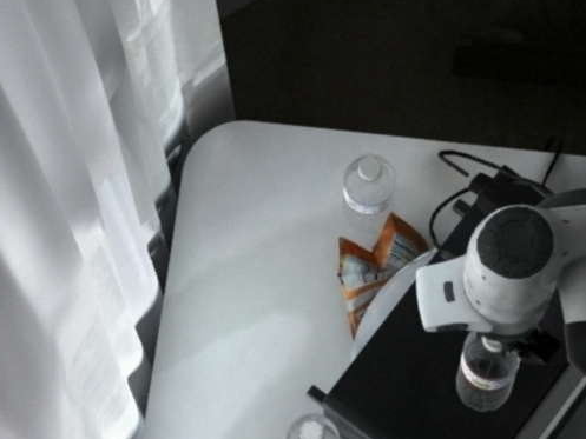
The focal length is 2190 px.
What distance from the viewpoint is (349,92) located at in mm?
3605

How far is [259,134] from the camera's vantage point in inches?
110.43

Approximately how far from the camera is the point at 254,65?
3623 mm

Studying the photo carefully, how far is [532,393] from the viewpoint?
2.493m

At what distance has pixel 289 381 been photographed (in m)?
2.715

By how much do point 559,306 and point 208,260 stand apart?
1.580 feet

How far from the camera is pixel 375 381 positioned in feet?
8.210

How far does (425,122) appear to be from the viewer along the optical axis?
3.586 m

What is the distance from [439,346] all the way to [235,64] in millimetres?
1213

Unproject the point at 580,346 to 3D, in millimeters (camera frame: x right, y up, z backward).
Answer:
(264, -117, -2004)

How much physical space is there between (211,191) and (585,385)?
1.885 feet

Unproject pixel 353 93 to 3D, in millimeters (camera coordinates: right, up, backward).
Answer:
(99, 208, -3604)

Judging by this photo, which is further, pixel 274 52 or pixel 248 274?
pixel 274 52

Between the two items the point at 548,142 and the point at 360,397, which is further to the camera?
the point at 548,142

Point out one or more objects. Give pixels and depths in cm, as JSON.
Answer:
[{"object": "clear water bottle", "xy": [370, 213], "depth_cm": 266.5}]

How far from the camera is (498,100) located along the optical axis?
359.3cm

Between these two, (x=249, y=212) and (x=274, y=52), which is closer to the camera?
(x=249, y=212)

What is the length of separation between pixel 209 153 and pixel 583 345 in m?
0.904
